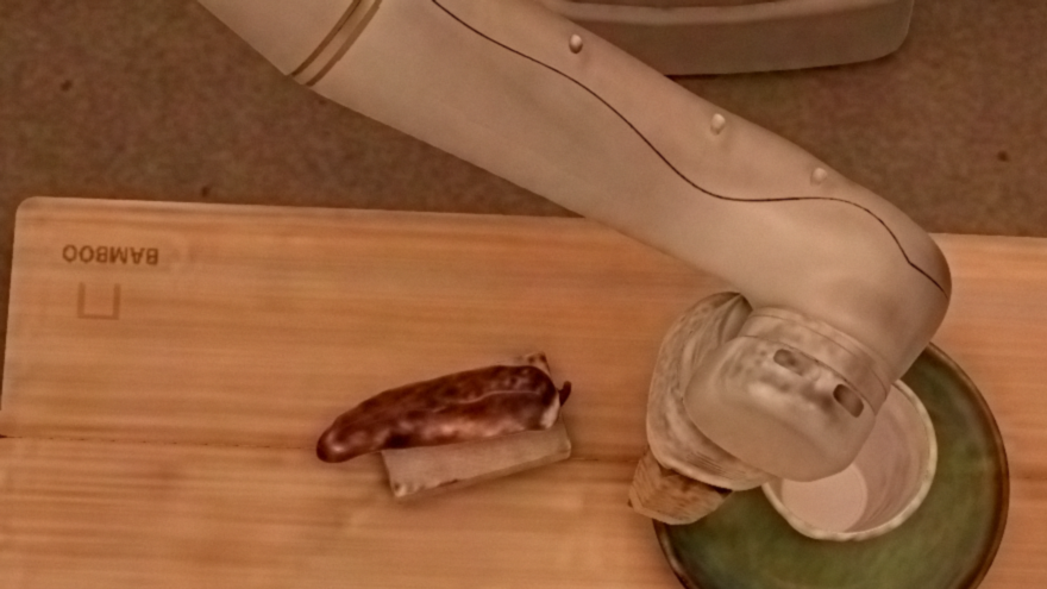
Looking at this picture, how long is the reddish-brown curved cylinder at pixel [464, 420]? Measure in m. Just the number.
0.14
Does the reddish-brown curved cylinder at pixel [464, 420] surpass 0.02 m in width?
Yes.
Find the depth of the reddish-brown curved cylinder at pixel [464, 420]. Measure in m. Just the number.
2.02
